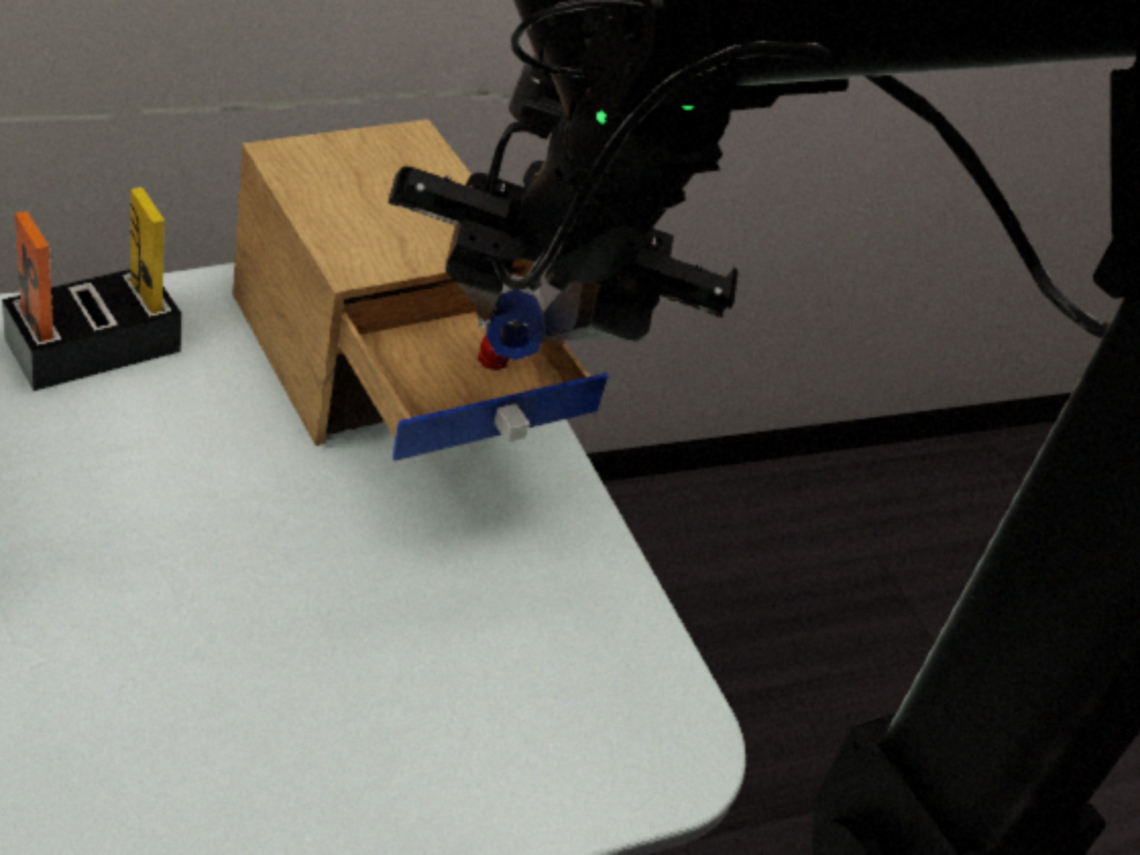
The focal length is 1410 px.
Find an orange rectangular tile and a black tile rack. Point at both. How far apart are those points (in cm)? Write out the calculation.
Orange rectangular tile: at (35, 316), depth ≈ 81.0 cm
Black tile rack: at (82, 349), depth ≈ 82.3 cm
Gap in the image plane ≈ 3.0 cm
Depth gap = 82.3 - 81.0 = 1.3 cm
Distance = √(gap in the image plane² + depth gap²) = √(3.0² + 1.3²) = 3.3 cm
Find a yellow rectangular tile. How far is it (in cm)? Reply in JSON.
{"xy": [149, 253], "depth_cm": 82.2}
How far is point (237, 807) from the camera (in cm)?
65.2
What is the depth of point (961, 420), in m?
1.950
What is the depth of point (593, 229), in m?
0.596
